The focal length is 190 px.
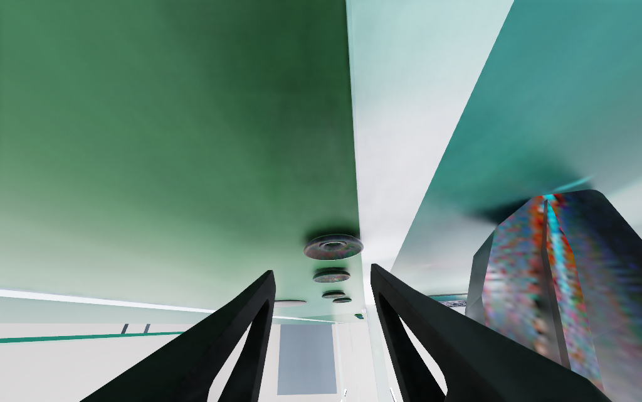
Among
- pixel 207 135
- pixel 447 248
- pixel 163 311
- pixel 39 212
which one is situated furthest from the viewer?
pixel 163 311

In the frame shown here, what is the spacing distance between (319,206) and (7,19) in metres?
0.089

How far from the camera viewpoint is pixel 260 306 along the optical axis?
0.084m

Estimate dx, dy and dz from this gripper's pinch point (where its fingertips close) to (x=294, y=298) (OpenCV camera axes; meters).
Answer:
(-0.051, 0.144, 0.254)

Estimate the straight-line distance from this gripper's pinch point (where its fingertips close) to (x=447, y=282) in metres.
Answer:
0.302

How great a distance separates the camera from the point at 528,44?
4.1cm

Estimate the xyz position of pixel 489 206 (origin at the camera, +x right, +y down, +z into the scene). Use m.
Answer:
(0.091, 0.003, 0.102)

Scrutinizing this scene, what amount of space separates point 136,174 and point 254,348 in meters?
0.084

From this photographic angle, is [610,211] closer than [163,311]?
Yes

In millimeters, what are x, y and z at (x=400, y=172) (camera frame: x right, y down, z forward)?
(30, -11, 72)

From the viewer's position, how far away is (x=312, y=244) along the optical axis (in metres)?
0.115

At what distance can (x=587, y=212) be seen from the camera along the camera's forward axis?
0.288 ft

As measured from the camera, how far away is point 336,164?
2.75 inches

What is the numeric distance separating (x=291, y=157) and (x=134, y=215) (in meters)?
0.085

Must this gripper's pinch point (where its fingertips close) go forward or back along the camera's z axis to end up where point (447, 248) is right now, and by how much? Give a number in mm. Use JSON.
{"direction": "forward", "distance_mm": 49}

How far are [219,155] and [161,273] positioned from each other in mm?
175

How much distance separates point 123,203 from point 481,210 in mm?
176

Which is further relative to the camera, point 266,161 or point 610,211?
point 610,211

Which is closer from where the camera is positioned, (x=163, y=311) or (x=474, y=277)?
(x=474, y=277)

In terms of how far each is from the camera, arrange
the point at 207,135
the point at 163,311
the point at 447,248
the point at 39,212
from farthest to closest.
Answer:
the point at 163,311
the point at 447,248
the point at 39,212
the point at 207,135

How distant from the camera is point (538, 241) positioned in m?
0.086

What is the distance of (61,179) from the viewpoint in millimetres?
68

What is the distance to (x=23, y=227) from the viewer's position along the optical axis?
0.093 metres

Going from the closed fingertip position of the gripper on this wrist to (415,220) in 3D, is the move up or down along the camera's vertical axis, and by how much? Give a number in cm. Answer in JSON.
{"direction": "up", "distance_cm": 3.1}

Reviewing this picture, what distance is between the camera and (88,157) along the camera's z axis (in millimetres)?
61

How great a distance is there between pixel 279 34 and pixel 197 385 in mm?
80

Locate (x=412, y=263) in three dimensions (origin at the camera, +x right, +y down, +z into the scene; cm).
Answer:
(9.3, 6.3, 19.2)
